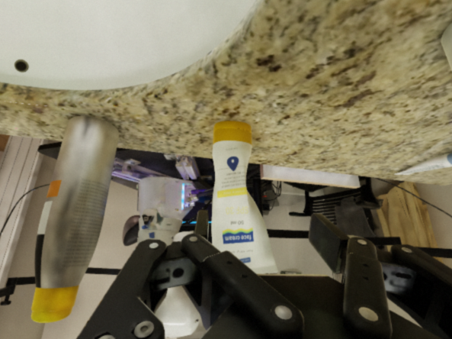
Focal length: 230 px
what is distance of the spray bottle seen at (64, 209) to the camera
About 20.8 cm
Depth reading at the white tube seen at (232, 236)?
About 21.9 cm
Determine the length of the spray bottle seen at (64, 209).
About 16.5 cm
